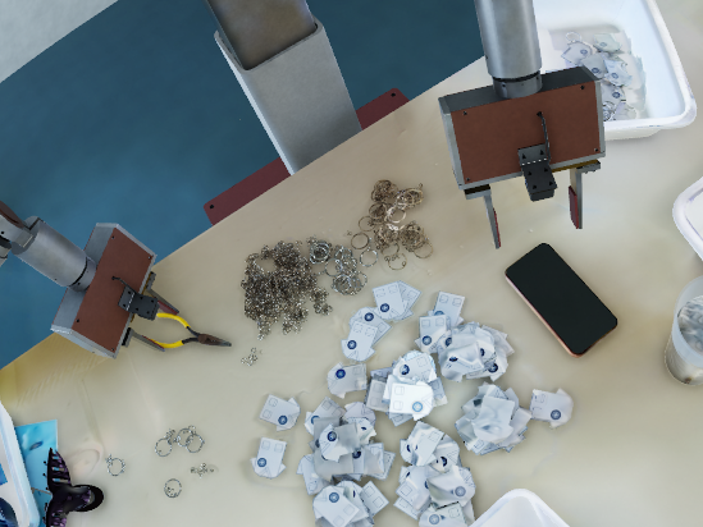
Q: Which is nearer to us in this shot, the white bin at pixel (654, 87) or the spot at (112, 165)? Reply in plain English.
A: It looks like the white bin at pixel (654, 87) is nearer.
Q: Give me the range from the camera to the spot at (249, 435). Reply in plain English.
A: The depth is 76.1 centimeters.
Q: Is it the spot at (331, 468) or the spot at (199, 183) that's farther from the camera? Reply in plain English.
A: Looks like the spot at (199, 183).
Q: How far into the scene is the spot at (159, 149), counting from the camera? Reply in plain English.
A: I'd estimate 210.6 centimeters.
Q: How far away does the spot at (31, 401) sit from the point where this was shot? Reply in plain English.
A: I'd say 86.5 centimeters.
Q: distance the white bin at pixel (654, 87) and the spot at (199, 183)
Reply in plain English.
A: About 150.3 centimeters, straight-line.
